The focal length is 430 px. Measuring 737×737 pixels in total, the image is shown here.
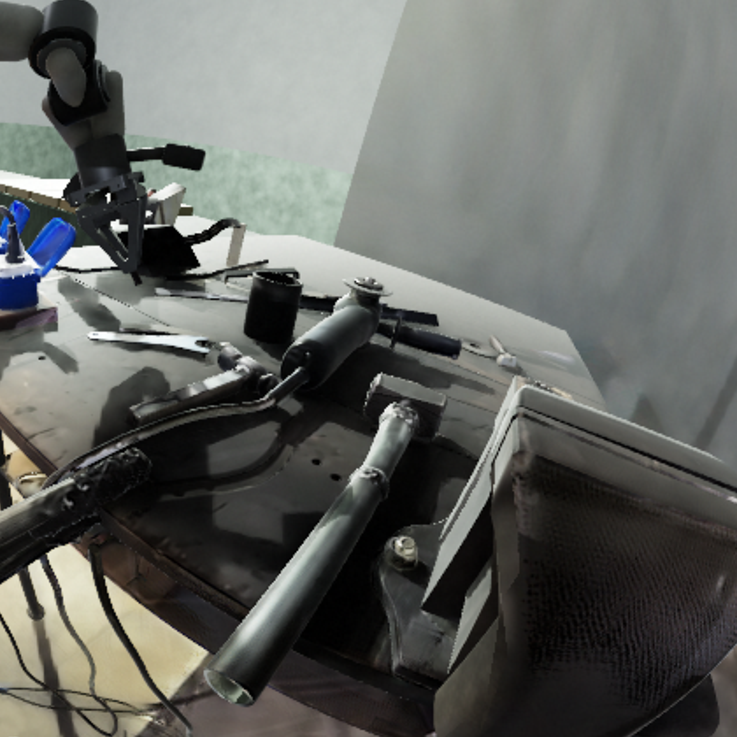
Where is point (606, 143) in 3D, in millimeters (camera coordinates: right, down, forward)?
(814, -753, 1158)

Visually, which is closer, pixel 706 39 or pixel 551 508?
pixel 551 508

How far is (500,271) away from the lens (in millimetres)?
1402

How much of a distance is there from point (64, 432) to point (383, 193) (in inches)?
54.12

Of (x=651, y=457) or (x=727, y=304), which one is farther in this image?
(x=727, y=304)

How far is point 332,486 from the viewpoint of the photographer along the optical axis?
0.312m

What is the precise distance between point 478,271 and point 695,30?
1331 mm

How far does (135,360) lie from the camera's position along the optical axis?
0.384 m

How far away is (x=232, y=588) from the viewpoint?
0.203 metres

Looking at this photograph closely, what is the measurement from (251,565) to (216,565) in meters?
0.020

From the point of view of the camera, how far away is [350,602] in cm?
21.9

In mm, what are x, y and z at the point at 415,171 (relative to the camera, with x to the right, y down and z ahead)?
(165, -683, 1373)

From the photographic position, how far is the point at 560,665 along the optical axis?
0.086 m

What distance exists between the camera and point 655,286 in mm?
1256

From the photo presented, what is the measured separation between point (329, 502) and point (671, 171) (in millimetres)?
1558

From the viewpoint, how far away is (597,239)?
127.3 centimetres

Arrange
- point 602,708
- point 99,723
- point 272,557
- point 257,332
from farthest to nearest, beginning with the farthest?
point 99,723, point 257,332, point 272,557, point 602,708
